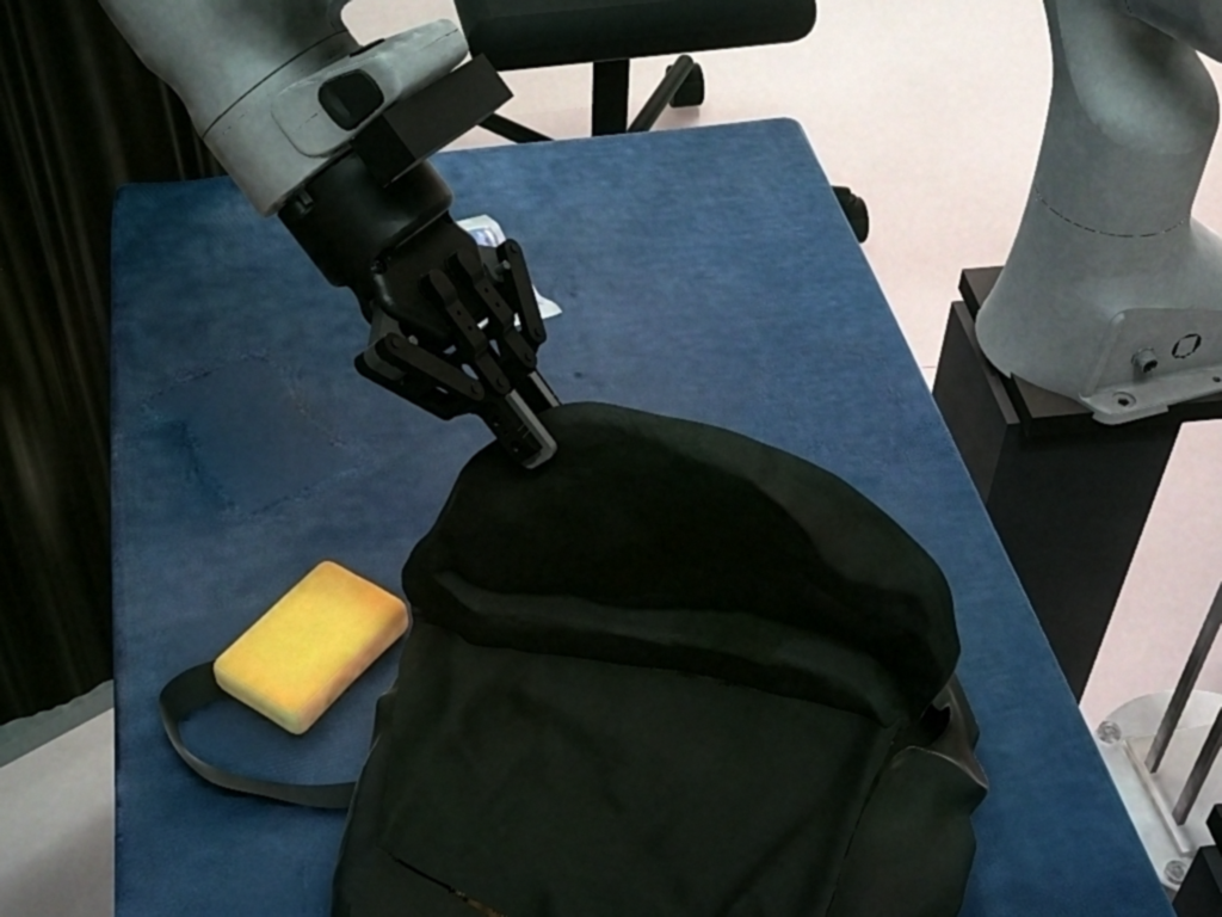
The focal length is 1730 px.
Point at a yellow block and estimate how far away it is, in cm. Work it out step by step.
Location: (284, 681)
Opposite edges: (249, 706), (372, 583)
Size in pixels = sqrt((372 - 249)**2 + (706 - 583)**2) = 174 px
Real size ~ 11.0 cm
Distance = focal length * real size / size in pixels = 1730 * 11.0 / 174 = 109.4 cm
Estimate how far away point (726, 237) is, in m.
1.410
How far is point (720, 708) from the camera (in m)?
0.949
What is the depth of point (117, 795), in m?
1.020
